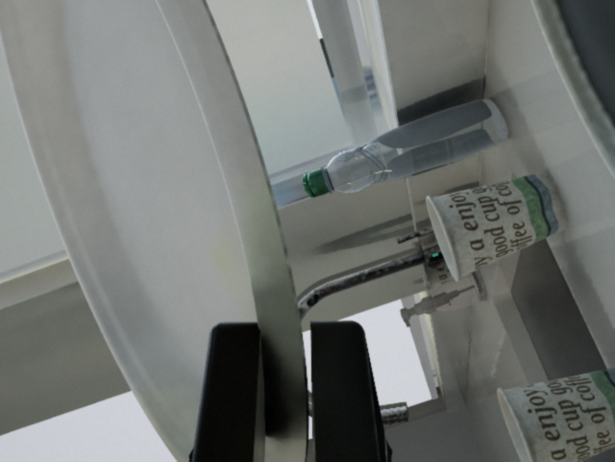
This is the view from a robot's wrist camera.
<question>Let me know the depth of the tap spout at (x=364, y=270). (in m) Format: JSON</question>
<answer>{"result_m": 1.043}</answer>
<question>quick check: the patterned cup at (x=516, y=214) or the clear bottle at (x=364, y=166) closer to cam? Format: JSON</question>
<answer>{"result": "patterned cup"}</answer>
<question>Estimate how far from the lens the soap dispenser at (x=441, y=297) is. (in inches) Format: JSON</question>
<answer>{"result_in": 52.7}</answer>
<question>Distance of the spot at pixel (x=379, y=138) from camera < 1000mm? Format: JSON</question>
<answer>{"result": true}</answer>
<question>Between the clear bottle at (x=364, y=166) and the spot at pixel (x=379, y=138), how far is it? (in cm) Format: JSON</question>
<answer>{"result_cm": 4.0}</answer>
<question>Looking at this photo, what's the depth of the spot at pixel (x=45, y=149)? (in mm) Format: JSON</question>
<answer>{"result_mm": 197}</answer>
